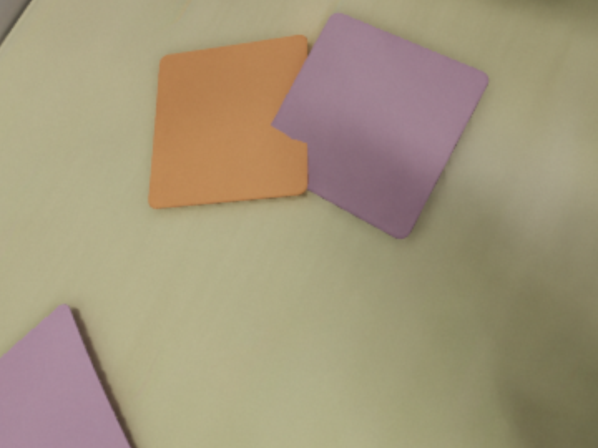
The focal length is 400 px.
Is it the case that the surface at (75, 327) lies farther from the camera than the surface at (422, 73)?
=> yep
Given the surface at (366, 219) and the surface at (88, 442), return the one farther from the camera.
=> surface at (88, 442)
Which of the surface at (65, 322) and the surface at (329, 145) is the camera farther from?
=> surface at (65, 322)
